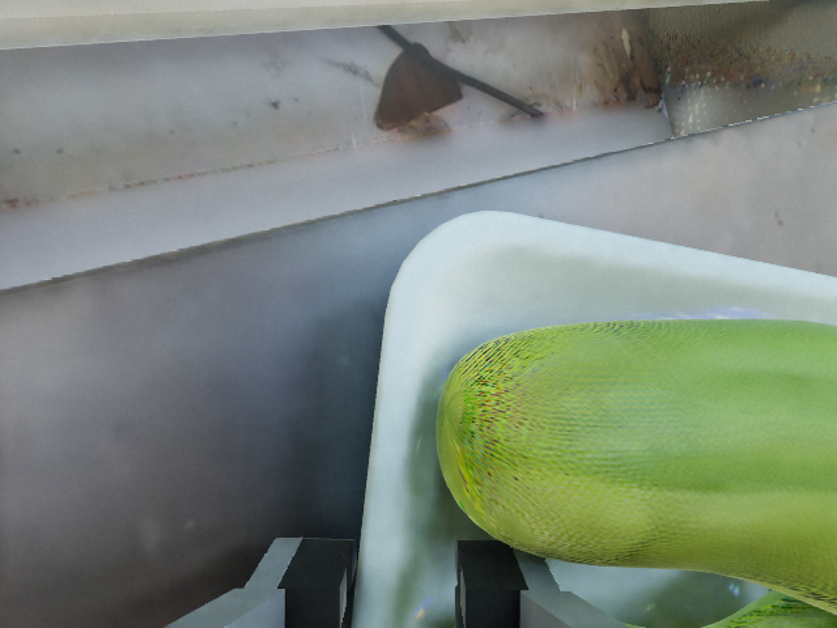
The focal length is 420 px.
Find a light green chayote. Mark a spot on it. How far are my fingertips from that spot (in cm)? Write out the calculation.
Where the fingertips would meet: pixel (405, 571), depth ≈ 8.2 cm
Light green chayote: pixel (716, 435), depth ≈ 6.5 cm
Ahead = object depth - fingertip depth = 6.5 - 8.2 = -1.7 cm
Right of the fingertips ≈ 4.8 cm
Down from the fingertips ≈ -3.2 cm
Distance = sqrt(ahead^2 + right^2 + down^2) = sqrt((-1.7)^2 + 4.8^2 + (-3.2)^2) = 6.0 cm
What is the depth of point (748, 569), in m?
0.07
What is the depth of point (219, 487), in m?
0.09
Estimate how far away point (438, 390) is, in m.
0.09
